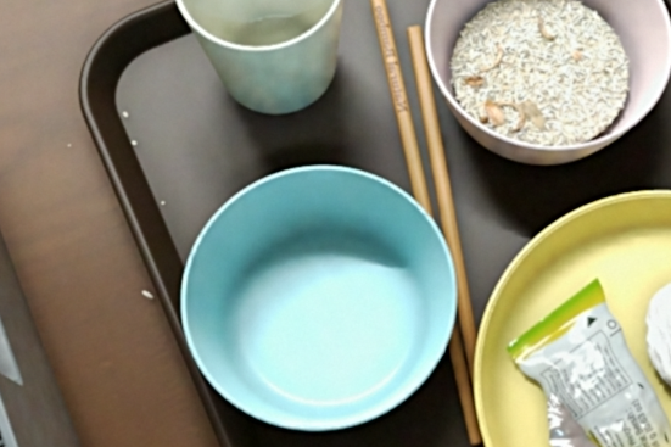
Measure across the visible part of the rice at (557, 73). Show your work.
Physical size ≈ 8.8 cm
Edge pixels: (459, 38), (624, 97)
Size in the image = √((624 − 459)² + (97 − 38)²) = 175 px
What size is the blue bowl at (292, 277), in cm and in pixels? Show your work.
Physical size ≈ 11.9 cm
Edge pixels: (181, 298), (456, 298)
Size in the image = 456 − 181 = 275 px
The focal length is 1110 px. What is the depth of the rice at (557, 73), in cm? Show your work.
Depth = focal length × physical size ÷ size in the image = 1110 × 8.8 ÷ 175 = 55.8 cm
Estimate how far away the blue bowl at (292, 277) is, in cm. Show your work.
Depth = focal length × physical size ÷ size in the image = 1110 × 11.9 ÷ 275 = 48.0 cm
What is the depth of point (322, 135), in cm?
55.7
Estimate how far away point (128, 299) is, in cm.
52.7
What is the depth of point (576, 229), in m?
0.527
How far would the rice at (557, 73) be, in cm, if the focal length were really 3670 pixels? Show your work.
Depth = focal length × physical size ÷ size in the image = 3670 × 8.8 ÷ 175 = 184.5 cm
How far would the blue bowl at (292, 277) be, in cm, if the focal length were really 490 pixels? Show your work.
Depth = focal length × physical size ÷ size in the image = 490 × 11.9 ÷ 275 = 21.2 cm
